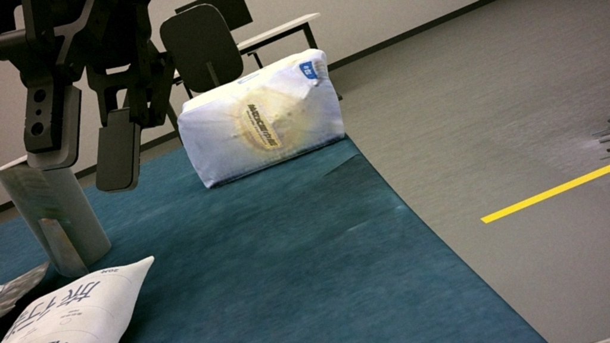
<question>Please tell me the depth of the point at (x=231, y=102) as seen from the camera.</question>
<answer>56.7 centimeters.</answer>
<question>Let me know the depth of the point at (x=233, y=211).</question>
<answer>Approximately 50.4 centimeters.</answer>
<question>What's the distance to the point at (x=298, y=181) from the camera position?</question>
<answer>I'd say 51.0 centimeters.</answer>
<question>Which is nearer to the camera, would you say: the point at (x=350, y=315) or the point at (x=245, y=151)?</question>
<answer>Pretty sure it's the point at (x=350, y=315).</answer>
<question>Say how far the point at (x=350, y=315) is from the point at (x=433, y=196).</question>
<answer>Estimated: 179.5 centimeters.</answer>
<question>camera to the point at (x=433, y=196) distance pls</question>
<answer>That's 200.1 centimeters.</answer>
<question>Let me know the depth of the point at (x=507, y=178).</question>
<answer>Roughly 190.1 centimeters.</answer>
